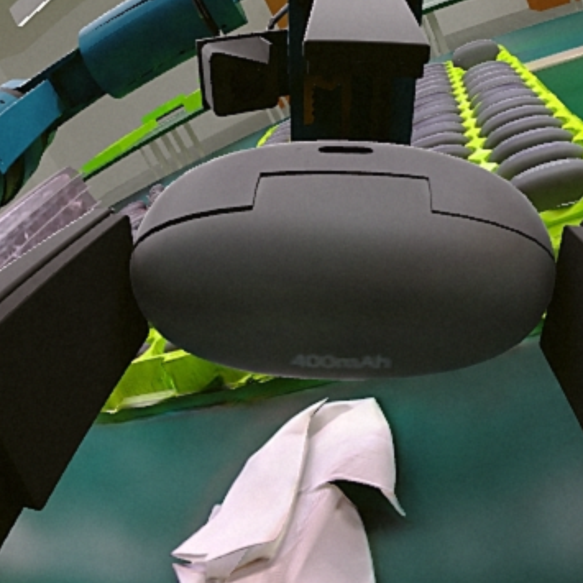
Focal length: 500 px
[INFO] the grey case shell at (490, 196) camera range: 0.07 meters
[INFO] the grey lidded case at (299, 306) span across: 0.03 meters
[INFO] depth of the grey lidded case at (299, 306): 0.06 meters
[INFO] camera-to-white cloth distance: 0.18 meters
